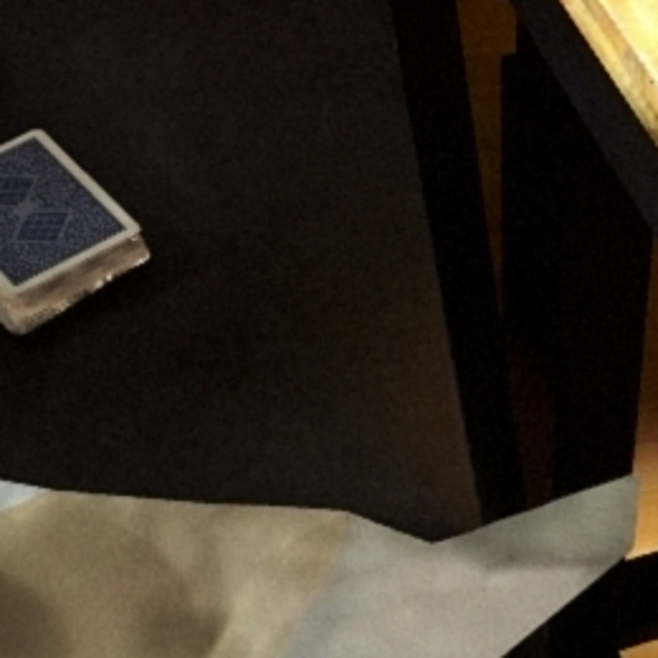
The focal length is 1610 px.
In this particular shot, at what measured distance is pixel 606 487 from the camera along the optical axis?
0.571 metres

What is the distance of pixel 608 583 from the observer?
1.181 metres

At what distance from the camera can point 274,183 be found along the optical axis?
2.397 feet

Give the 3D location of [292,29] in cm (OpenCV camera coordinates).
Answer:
(-1.7, -14.6, 81.0)

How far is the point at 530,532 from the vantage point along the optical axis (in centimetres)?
56.3

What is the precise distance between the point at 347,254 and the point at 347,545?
164 millimetres

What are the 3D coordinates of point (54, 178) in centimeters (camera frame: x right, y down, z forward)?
(-11.8, -6.4, 71.4)

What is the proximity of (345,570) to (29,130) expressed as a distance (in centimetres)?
30.5

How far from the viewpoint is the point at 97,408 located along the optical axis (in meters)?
0.644

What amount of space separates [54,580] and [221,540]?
0.062 meters

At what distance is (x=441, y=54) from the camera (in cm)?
128.6

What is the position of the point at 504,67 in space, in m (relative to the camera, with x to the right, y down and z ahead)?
(0.102, -0.151, 0.948)

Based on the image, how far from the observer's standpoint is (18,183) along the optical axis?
0.714m

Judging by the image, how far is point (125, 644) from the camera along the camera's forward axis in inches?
22.13

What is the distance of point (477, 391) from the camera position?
1.036m
